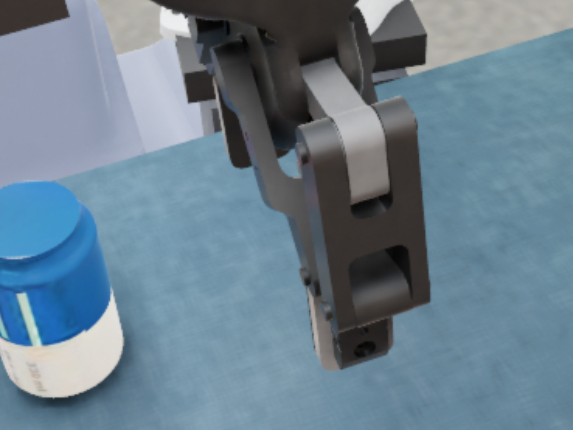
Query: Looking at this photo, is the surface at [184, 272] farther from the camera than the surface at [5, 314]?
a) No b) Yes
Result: b) Yes
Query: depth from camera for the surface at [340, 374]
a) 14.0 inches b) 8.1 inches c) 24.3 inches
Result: c) 24.3 inches
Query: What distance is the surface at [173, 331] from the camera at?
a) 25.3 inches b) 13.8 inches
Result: a) 25.3 inches
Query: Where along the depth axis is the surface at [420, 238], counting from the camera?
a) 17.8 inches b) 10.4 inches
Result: b) 10.4 inches
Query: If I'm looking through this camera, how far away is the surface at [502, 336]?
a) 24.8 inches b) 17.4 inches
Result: a) 24.8 inches
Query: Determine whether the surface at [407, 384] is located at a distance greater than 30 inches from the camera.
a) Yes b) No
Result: b) No
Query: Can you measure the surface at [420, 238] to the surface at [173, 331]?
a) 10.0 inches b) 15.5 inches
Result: b) 15.5 inches
